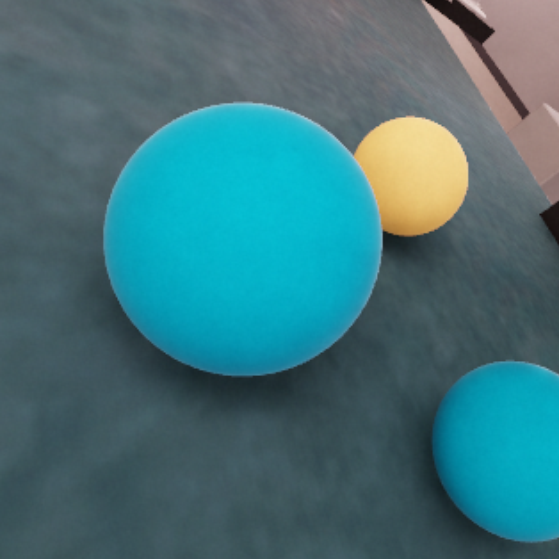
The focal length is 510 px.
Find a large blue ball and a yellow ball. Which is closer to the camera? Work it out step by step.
Large blue ball: pixel (251, 285), depth ≈ 9.0 cm
Yellow ball: pixel (428, 178), depth ≈ 19.1 cm
Depths: 9.0 < 19.1
Closer: large blue ball
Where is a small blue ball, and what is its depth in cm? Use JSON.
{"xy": [527, 474], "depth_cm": 12.9}
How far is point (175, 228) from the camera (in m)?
0.089
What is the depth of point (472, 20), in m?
0.647
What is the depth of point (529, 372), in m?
0.146
